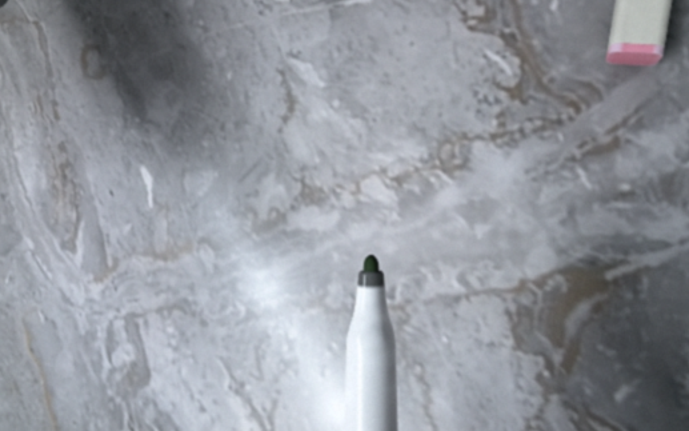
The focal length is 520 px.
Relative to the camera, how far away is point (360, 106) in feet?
0.503

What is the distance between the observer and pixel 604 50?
0.128m

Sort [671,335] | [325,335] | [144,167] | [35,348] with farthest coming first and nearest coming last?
1. [35,348]
2. [144,167]
3. [325,335]
4. [671,335]

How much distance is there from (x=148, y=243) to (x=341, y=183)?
0.075 m

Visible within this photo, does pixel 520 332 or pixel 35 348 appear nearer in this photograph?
pixel 520 332

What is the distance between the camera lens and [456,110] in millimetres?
142

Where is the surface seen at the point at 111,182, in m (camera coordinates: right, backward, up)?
(-0.083, -0.190, 0.012)

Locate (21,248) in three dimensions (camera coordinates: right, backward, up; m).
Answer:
(-0.124, -0.207, -0.013)

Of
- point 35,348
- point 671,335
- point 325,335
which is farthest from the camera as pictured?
point 35,348

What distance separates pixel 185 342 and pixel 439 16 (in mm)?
132

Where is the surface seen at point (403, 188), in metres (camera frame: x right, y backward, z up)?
(0.017, -0.149, 0.008)

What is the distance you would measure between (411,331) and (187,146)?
0.315ft

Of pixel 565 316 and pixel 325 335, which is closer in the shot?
pixel 565 316

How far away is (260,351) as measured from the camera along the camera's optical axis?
16.8 centimetres

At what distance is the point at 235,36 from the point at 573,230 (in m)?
0.120

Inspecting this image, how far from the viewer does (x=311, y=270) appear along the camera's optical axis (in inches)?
6.33

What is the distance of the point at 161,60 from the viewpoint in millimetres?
180

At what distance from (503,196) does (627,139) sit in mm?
34

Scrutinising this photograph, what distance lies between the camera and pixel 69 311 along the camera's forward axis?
19.8cm

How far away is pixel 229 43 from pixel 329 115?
4.4 cm

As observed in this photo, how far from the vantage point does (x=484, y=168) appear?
140mm

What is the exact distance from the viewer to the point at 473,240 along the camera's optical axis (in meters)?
0.142
